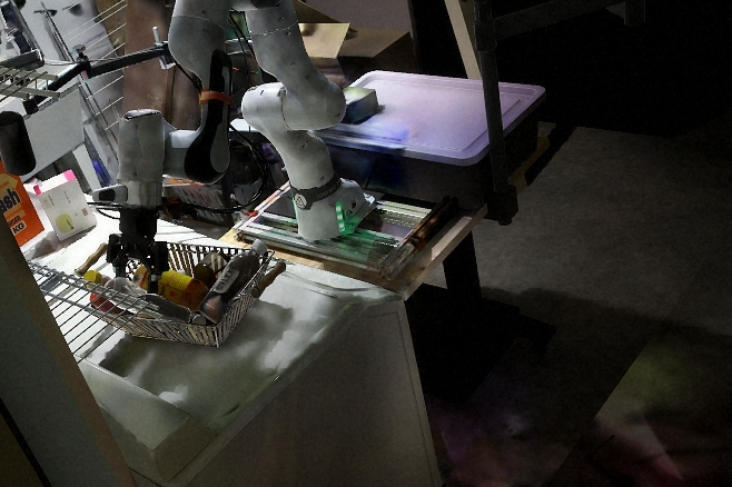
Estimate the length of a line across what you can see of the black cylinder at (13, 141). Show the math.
Physical size: about 8.7 cm
Opposite edges: (4, 110), (23, 175)
Apparent size = sqrt((23 - 4)^2 + (175 - 110)^2) = 68 px
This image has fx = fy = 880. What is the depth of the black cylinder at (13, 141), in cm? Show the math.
Depth = focal length * physical size / apparent size = 880 * 8.7 / 68 = 112.6 cm
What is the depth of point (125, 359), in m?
1.801
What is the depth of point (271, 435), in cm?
165.8
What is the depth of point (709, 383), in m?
2.600
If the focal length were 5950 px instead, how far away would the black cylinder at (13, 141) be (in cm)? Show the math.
Depth = focal length * physical size / apparent size = 5950 * 8.7 / 68 = 761.2 cm
